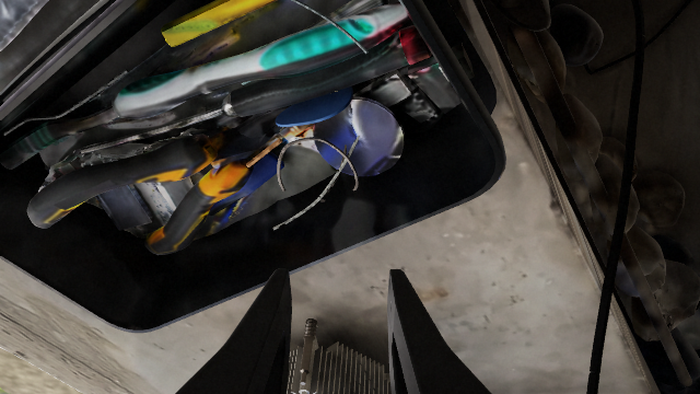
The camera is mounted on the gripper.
Can you tell me whether the long thin black rod near [631, 141] or the yellow strip near [200, 23] is closer to the camera? Return JSON. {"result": "yellow strip"}
What's the z-distance of the shiny blue-purple disc near [368, 154] from the camera? Answer in metres. Round it. Return JSON. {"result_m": 0.20}
The yellow strip near [200, 23] to the long thin black rod near [631, 141], how far? Answer in metres. Round it. Return JSON. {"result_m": 0.25}
distance from camera to the point at [276, 48]? Answer in metres. Round it. Return JSON. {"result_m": 0.17}
What's the z-distance of the point at [254, 286] from the camera? Answer in metres. Round it. Return JSON. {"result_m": 0.22}
